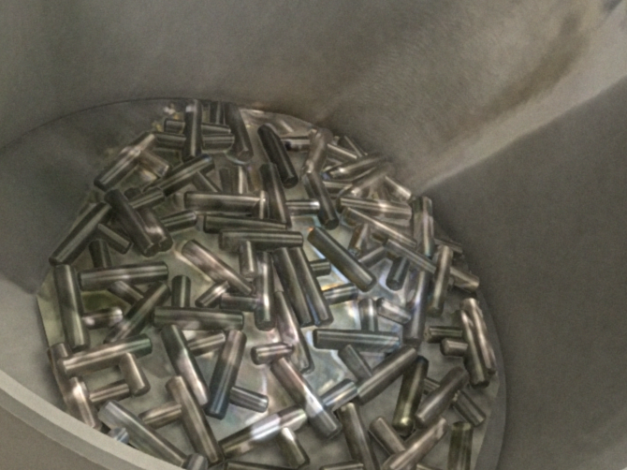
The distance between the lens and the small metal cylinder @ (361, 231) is 54 cm.
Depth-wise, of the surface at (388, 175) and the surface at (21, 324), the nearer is the surface at (21, 324).
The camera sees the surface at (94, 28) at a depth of 52 cm.
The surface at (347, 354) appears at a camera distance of 49 cm.
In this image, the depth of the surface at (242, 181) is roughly 54 cm.
